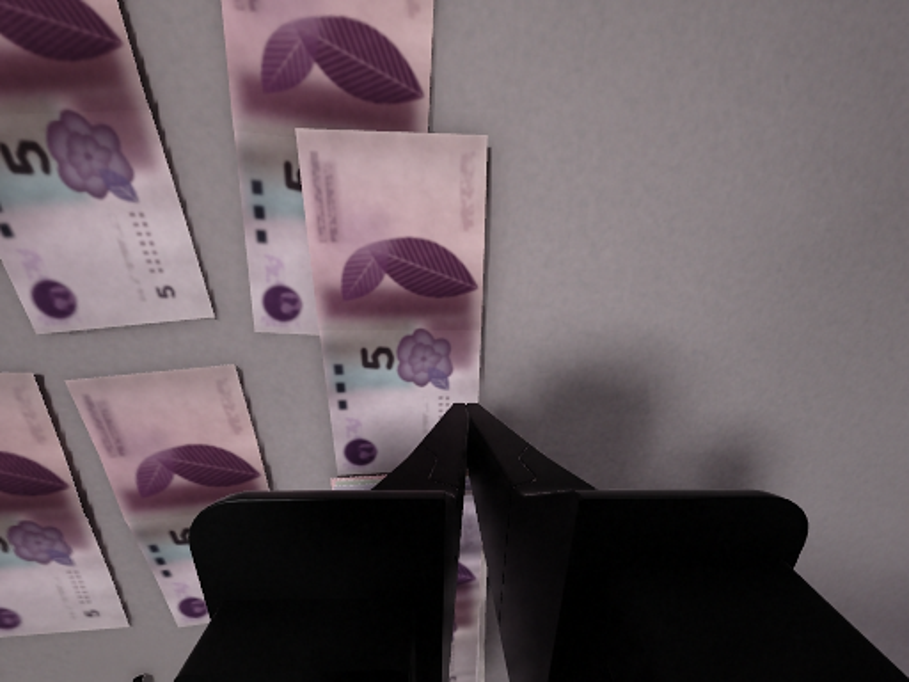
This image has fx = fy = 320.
- the purple banknote at (x=379, y=185) distance along gripper axis: 2.4 cm
- pre-approach TCP alignment for the purple banknote at (x=379, y=185): Left by 2.9 cm, up by 7.7 cm
- the spot at (x=569, y=308) sideways correction: Right by 4.6 cm
